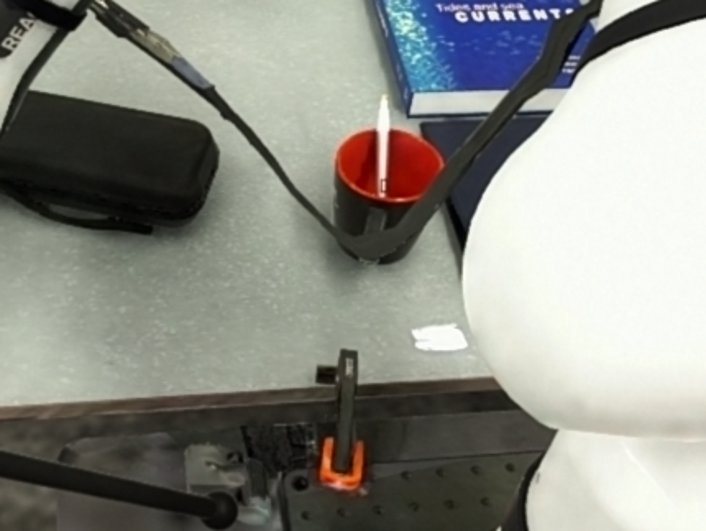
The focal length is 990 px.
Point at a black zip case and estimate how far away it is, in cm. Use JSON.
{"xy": [94, 148], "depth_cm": 86.2}
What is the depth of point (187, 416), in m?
1.67
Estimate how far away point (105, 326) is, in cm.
81.3
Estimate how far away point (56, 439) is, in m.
1.63
